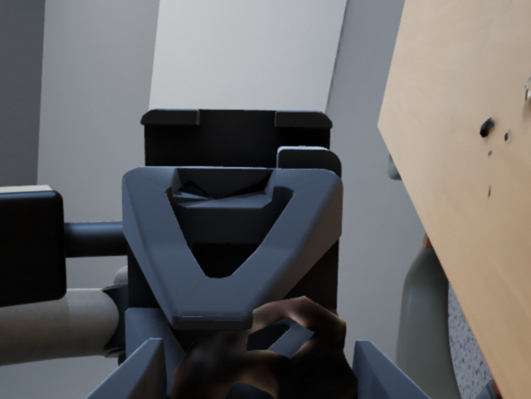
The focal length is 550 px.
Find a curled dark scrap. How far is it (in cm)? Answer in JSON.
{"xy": [226, 366], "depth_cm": 10.6}
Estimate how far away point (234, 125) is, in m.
0.193
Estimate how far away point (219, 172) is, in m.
0.169
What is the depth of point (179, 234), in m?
0.137
